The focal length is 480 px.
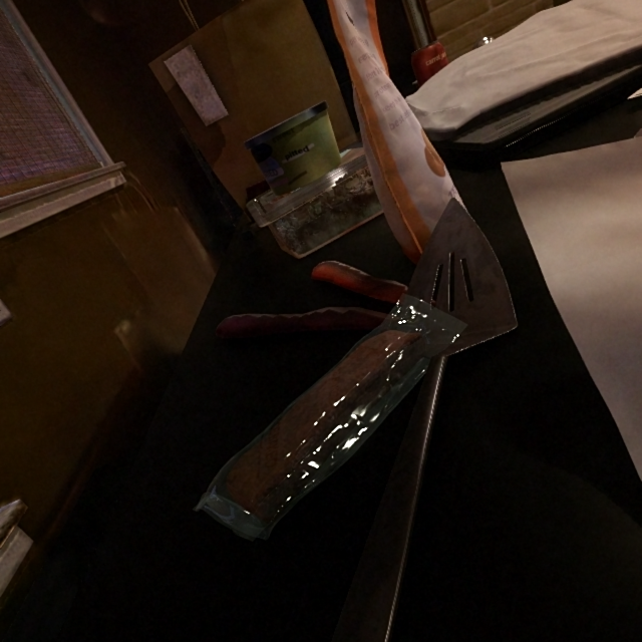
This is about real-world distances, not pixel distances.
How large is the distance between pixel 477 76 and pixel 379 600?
577mm

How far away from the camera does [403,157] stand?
298 mm

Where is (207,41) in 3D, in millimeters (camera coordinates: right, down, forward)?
(-152, -373, 636)

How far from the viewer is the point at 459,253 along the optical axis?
0.877 ft

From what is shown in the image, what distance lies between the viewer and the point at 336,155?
49.2cm

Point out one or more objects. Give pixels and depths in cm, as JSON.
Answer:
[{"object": "clear plastic food container", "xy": [355, 211], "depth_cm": 49.2}, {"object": "dark red wavy strip", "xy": [370, 317], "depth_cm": 30.0}, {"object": "slotted metal utensil", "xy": [373, 614], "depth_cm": 13.5}, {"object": "black laptop", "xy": [567, 105], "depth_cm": 45.4}, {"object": "plastic wrapped brown bar", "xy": [241, 498], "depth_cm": 18.0}]

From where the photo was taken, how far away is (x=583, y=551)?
0.129 m

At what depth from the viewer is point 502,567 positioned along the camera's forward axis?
13.5 centimetres

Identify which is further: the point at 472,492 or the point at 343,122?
the point at 343,122

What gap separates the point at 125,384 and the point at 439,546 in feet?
4.473

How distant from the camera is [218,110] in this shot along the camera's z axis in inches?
25.94

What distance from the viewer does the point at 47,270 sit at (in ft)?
4.119

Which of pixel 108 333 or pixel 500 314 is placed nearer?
pixel 500 314

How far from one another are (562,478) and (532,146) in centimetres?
40.4

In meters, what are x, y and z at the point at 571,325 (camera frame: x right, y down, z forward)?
(0.076, 0.001, 0.144)

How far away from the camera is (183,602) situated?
0.175 meters

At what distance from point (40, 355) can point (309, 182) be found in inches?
35.74

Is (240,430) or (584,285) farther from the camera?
(240,430)
